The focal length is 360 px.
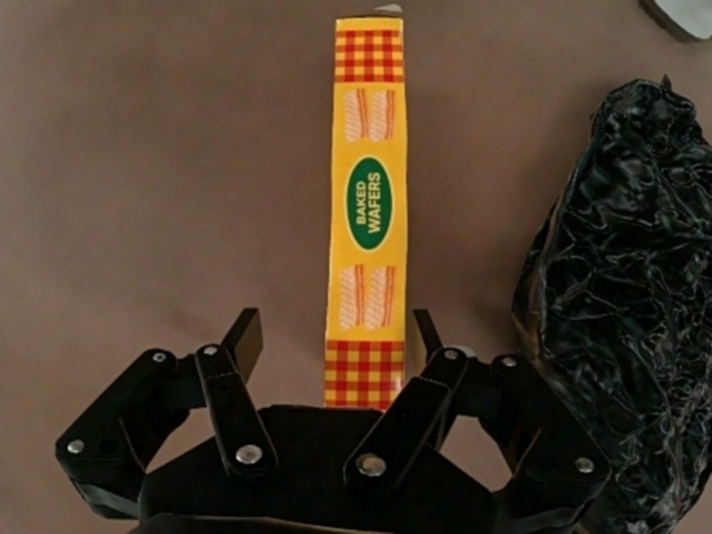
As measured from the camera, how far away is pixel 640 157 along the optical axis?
0.199 metres

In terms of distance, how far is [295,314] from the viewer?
0.245 m

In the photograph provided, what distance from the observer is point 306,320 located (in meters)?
0.245

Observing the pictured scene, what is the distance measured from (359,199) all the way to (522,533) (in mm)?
138

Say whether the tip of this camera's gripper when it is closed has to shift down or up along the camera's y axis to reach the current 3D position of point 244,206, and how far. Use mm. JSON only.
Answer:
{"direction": "up", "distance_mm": 69}

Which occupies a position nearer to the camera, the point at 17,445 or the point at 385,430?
the point at 385,430

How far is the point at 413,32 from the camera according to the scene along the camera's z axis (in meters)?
0.249

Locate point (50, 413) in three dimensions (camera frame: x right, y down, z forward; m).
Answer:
(-0.296, 0.142, 0.246)

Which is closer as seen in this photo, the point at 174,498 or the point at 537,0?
the point at 174,498

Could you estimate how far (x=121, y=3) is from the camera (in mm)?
254

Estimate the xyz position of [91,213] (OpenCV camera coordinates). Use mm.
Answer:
(-223, -45, 249)

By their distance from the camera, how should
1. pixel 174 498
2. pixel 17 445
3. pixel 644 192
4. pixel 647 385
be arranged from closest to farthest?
1. pixel 174 498
2. pixel 647 385
3. pixel 644 192
4. pixel 17 445

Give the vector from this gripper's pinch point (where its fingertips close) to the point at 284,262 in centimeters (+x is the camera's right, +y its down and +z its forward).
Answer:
(-3.9, -2.9, 7.6)

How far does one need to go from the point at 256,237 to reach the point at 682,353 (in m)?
0.374

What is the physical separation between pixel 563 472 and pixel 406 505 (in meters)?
0.037

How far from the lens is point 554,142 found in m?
0.246

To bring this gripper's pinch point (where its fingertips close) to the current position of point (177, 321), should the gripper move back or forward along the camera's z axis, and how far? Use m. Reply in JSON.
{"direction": "forward", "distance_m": 0.076}

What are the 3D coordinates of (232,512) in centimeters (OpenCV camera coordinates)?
(-2.5, 5.0, 6.0)

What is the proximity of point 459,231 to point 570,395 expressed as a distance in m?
0.131

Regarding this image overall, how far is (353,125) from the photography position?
0.521 feet

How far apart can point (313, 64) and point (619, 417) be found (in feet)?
1.026

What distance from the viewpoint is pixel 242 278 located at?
246 mm

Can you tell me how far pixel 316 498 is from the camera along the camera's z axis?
6.6 cm

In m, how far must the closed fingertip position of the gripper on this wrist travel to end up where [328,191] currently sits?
0.109

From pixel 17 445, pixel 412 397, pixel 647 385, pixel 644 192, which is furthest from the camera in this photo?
pixel 17 445

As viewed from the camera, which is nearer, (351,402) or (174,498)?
(174,498)

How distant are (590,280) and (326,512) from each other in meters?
0.256
